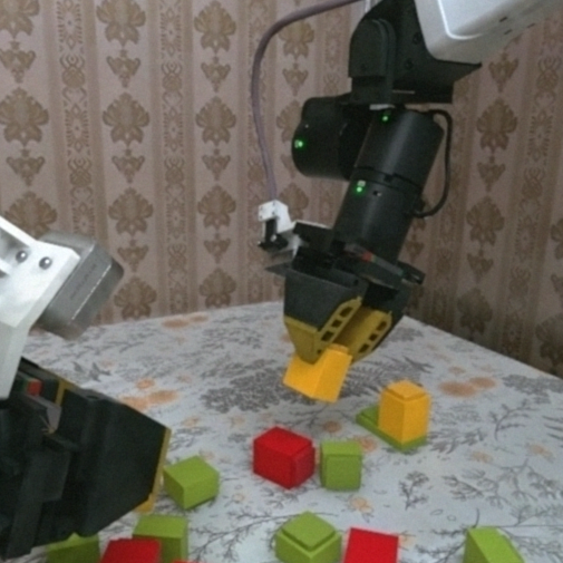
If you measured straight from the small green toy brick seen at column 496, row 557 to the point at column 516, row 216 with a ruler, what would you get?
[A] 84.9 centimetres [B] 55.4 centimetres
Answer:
[B]
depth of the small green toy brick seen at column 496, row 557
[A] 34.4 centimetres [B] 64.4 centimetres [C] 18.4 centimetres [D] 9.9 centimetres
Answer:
[A]
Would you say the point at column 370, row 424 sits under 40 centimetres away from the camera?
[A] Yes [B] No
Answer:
[B]
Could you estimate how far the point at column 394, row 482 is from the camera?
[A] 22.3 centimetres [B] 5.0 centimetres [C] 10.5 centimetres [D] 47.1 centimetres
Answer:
[D]
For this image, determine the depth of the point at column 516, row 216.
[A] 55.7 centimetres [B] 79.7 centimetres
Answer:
[B]
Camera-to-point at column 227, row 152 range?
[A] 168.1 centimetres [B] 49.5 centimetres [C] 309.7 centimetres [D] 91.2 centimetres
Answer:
[D]
